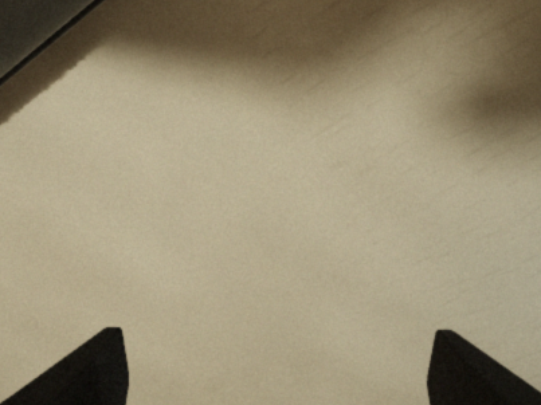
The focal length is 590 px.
### Find the distance between point 289,114 and point 462,183.
(A) 32 millimetres
(B) 151 millimetres
(C) 69 millimetres
(D) 329 millimetres
D

### Point 63,46 — depth?
(A) 937 millimetres
(B) 261 millimetres
(C) 495 millimetres
(D) 1773 millimetres
A

### how about point 301,184, is it farther than 2000 millimetres from the camera
(A) Yes
(B) No
B

### Quick one: how much further out is point 498,228 than point 322,39?
(A) 104 millimetres
(B) 154 millimetres
B

### Say the depth of point 289,114.
(A) 984 millimetres
(B) 1415 millimetres
A

